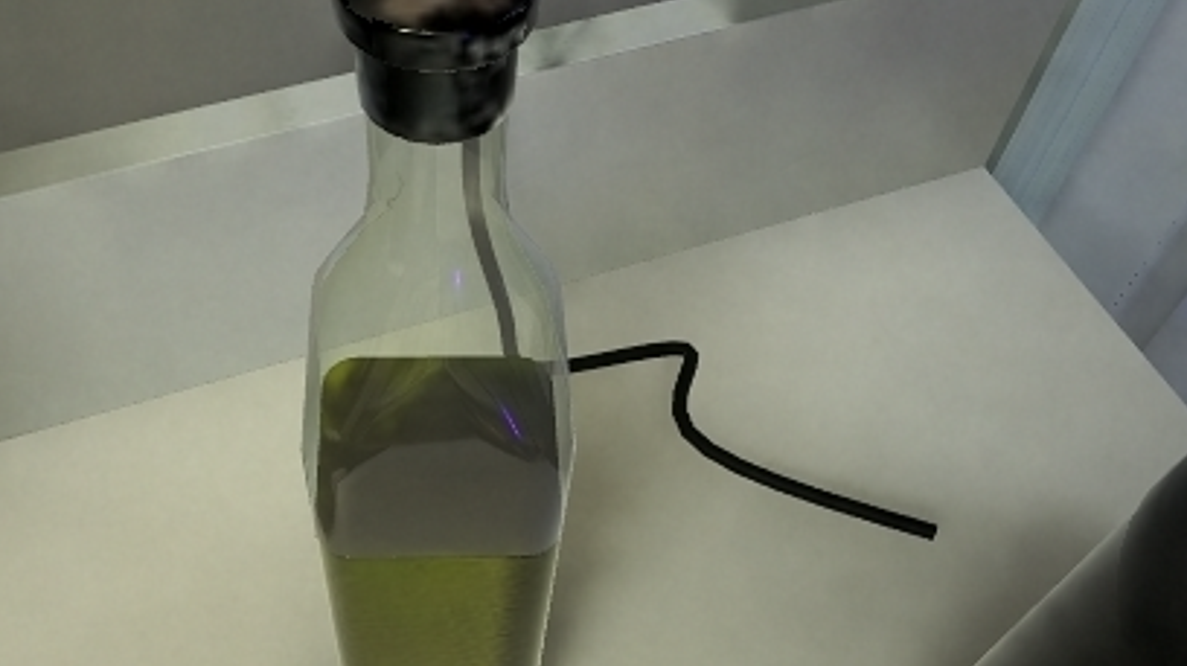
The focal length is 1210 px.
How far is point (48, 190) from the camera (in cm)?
35.7
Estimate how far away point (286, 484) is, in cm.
43.2
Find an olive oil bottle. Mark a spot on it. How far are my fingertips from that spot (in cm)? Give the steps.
Where the fingertips would meet: pixel (552, 625), depth ≈ 8.2 cm
Olive oil bottle: pixel (408, 353), depth ≈ 22.5 cm
Forward = object depth - fingertip depth = 22.5 - 8.2 = 14.3 cm
Right of the fingertips ≈ -1.9 cm
Down from the fingertips ≈ -3.0 cm
Straight-line distance = sqrt(forward^2 + right^2 + down^2) = sqrt(14.3^2 + (-1.9)^2 + (-3.0)^2) = 14.7 cm
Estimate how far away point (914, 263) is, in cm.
50.0
